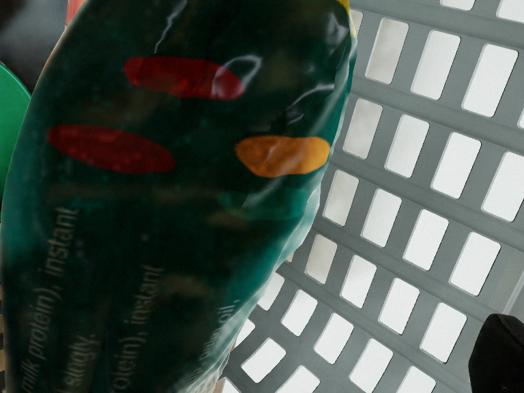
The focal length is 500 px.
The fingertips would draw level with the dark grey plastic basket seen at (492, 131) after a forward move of 11cm.
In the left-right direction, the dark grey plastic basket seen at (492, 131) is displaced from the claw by 10cm right.
